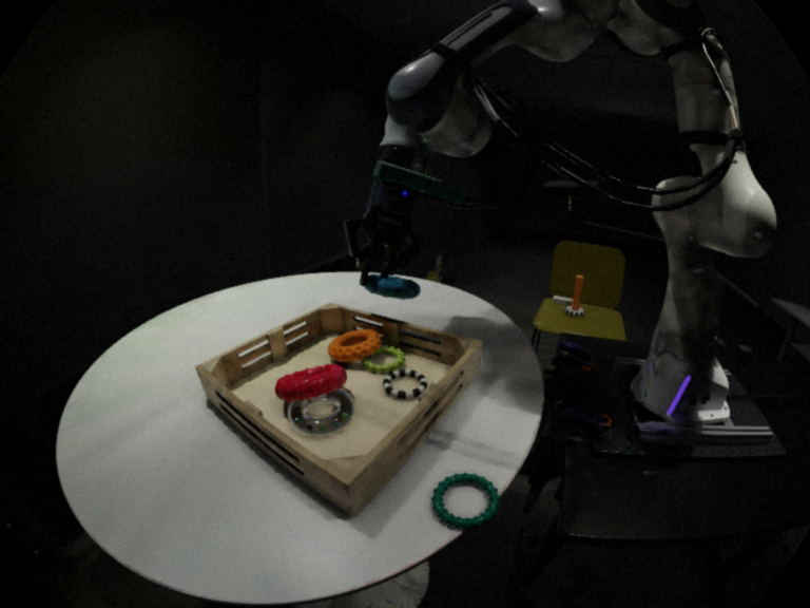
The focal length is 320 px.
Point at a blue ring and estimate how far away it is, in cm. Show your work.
Location: (389, 284)
Endpoints: (366, 283), (420, 290)
Apparent span = sqrt((420 - 366)^2 + (290 - 283)^2) = 54 px
Actual span ≈ 8.9 cm
Distance from the camera = focal length * actual span / apparent span = 320 * 8.9 / 54 = 52.7 cm
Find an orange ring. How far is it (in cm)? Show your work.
Location: (348, 347)
Endpoints: (329, 354), (381, 336)
Apparent span = sqrt((381 - 329)^2 + (354 - 336)^2) = 55 px
Actual span ≈ 8.7 cm
Distance from the camera = focal length * actual span / apparent span = 320 * 8.7 / 55 = 50.6 cm
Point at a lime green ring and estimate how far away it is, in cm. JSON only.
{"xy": [393, 367], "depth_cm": 45.9}
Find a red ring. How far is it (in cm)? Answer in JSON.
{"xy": [324, 383], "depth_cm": 35.5}
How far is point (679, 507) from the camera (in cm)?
25.9
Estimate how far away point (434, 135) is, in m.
0.39
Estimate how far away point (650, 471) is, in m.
0.34
